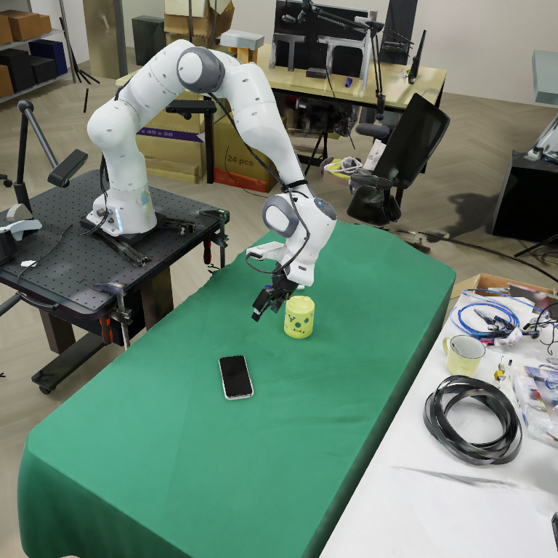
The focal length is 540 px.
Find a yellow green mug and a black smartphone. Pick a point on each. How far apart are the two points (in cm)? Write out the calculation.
Yellow green mug: at (300, 304), depth: about 157.5 cm
Black smartphone: at (238, 369), depth: about 147.0 cm
Gap in the image plane: about 24.1 cm
Depth gap = 157.5 - 147.0 = 10.5 cm
Total distance = sqrt(gap in the image plane^2 + depth gap^2) = sqrt(24.1^2 + 10.5^2) = 26.3 cm
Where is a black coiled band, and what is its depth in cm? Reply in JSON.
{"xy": [445, 439], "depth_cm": 131.0}
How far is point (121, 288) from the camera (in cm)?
145.9
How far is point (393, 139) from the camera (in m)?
2.760
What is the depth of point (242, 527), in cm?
112.1
